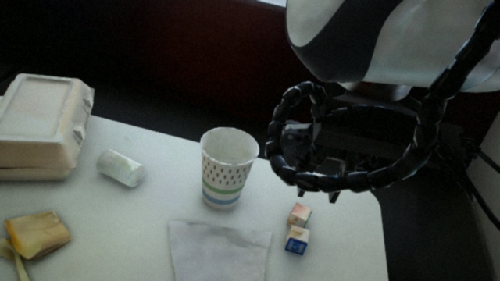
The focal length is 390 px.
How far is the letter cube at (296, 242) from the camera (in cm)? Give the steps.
Actual span ≈ 3.9 cm
Endpoints: (293, 252), (301, 227)
Span in pixels = √((301 − 293)² + (252 − 227)²) = 26 px
Distance = focal length × actual span ÷ span in pixels = 390 × 3.9 ÷ 26 = 58.5 cm
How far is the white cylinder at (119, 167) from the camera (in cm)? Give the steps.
Actual span ≈ 7.5 cm
Endpoints: (98, 157), (141, 178)
Span in pixels = √((141 − 98)² + (178 − 157)²) = 48 px
Distance = focal length × actual span ÷ span in pixels = 390 × 7.5 ÷ 48 = 60.9 cm
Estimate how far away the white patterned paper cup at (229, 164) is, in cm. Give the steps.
Actual span ≈ 13.0 cm
Endpoints: (228, 127), (232, 208)
Span in pixels = √((232 − 228)² + (208 − 127)²) = 81 px
Distance = focal length × actual span ÷ span in pixels = 390 × 13.0 ÷ 81 = 62.6 cm
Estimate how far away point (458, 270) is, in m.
0.947
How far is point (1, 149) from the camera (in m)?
0.559
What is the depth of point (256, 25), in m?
1.140
